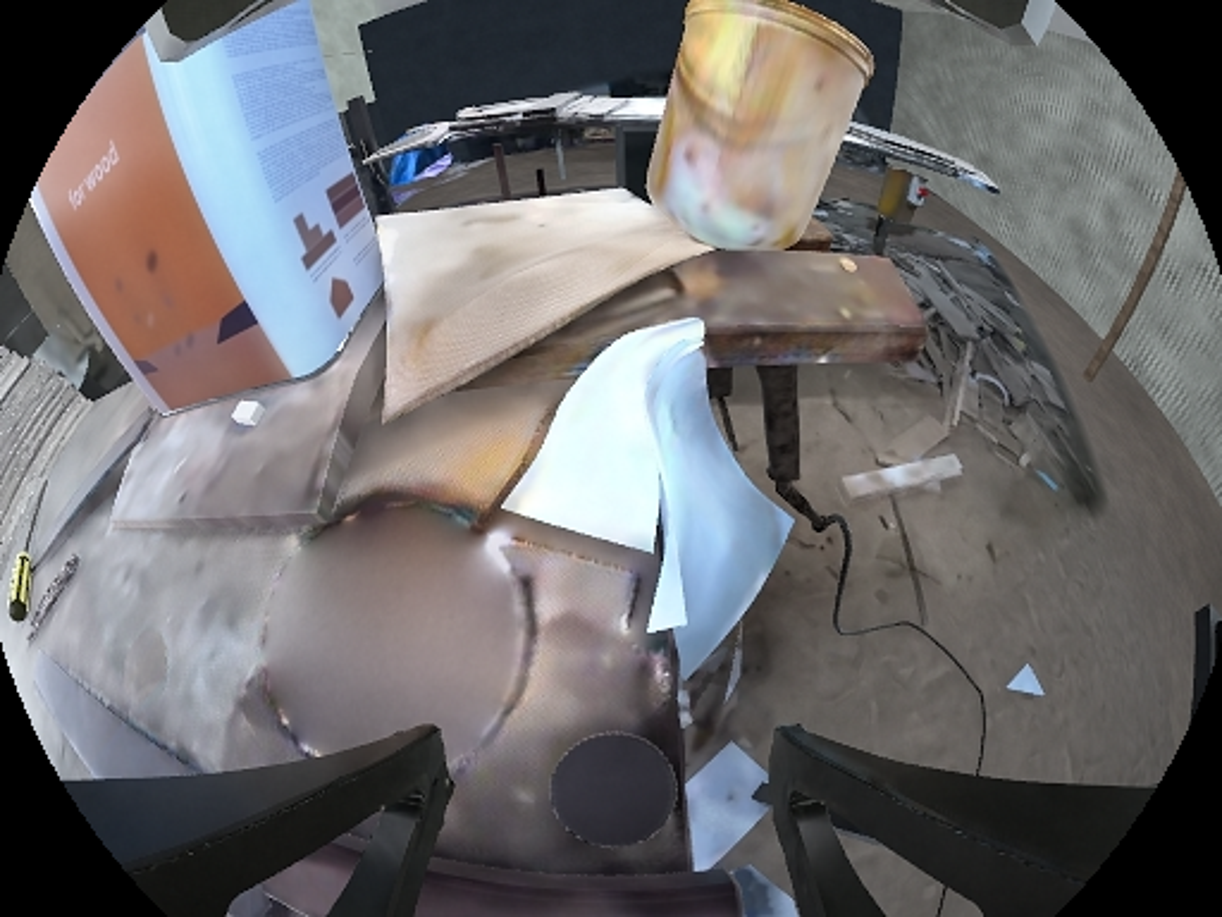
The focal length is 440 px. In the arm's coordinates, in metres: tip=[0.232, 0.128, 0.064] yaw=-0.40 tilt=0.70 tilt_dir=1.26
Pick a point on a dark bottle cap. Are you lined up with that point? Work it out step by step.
Dark bottle cap: at (619, 791)
Where the gripper would land, going straight down: (614, 762)
Gap right in the picture ≈ 0.001 m
Gap up in the picture ≈ -0.008 m
Picture right, in the arm's axes = (cos(yaw), sin(yaw)) = (cos(-0.40), sin(-0.40)) = (0.921, -0.389)
Picture up, in the arm's axes = (-sin(yaw), cos(yaw)) = (0.389, 0.921)
Move = gap right × picture right + gap up × picture up = 0.001 × (0.921, -0.389) + (-0.008) × (0.389, 0.921) = (-0.002, -0.008) m
Target = tip + move = (0.232, 0.128) + (-0.002, -0.008) = (0.230, 0.120) m
Distance to move = √((-0.002)² + (-0.008)²) = 0.008 m
Lined up (within 0.02 m)? 0.008 < 0.02, so yes
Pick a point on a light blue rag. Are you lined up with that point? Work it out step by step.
Light blue rag: at (643, 447)
Where the gripper would land, going straight down: (614, 762)
Gap right in the picture ≈ 0.011 m
Gap up in the picture ≈ 0.096 m
Picture right, in the arm's axes = (cos(yaw), sin(yaw)) = (cos(-0.40), sin(-0.40)) = (0.921, -0.389)
Picture up, in the arm's axes = (-sin(yaw), cos(yaw)) = (0.389, 0.921)
Move = gap right × picture right + gap up × picture up = 0.011 × (0.921, -0.389) + 0.096 × (0.389, 0.921) = (0.047, 0.084) m
Target = tip + move = (0.232, 0.128) + (0.047, 0.084) = (0.279, 0.212) m
Distance to move = √(0.047² + 0.084²) = 0.096 m
Lined up (within 0.02 m)? 0.096 ≥ 0.02, so no
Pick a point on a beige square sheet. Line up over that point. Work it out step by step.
Beige square sheet: at (533, 275)
Where the gripper would land, going straight down: (614, 762)
Gap right in the picture ≈ -0.031 m
Gap up in the picture ≈ 0.173 m
Picture right, in the arm's axes = (cos(yaw), sin(yaw)) = (cos(-0.40), sin(-0.40)) = (0.921, -0.389)
Picture up, in the arm's axes = (-sin(yaw), cos(yaw)) = (0.389, 0.921)
Move = gap right × picture right + gap up × picture up = -0.031 × (0.921, -0.389) + 0.173 × (0.389, 0.921) = (0.039, 0.171) m
Target = tip + move = (0.232, 0.128) + (0.039, 0.171) = (0.271, 0.299) m
Distance to move = √(0.039² + 0.171²) = 0.175 m
Lined up before the move (within 0.02 m)? 0.175 ≥ 0.02, so no
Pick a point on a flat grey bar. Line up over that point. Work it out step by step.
Flat grey bar: at (142, 428)
Where the gripper would land, going straight down: (614, 762)
Gap right in the picture ≈ -0.315 m
Gap up in the picture ≈ 0.127 m
Picture right, in the arm's axes = (cos(yaw), sin(yaw)) = (cos(-0.40), sin(-0.40)) = (0.921, -0.389)
Picture up, in the arm's axes = (-sin(yaw), cos(yaw)) = (0.389, 0.921)
Move = gap right × picture right + gap up × picture up = -0.315 × (0.921, -0.389) + 0.127 × (0.389, 0.921) = (-0.241, 0.240) m
Target = tip + move = (0.232, 0.128) + (-0.241, 0.240) = (-0.009, 0.368) m
Distance to move = √((-0.241)² + 0.240²) = 0.340 m
Lined up before the move (within 0.02 m)? 0.340 ≥ 0.02, so no
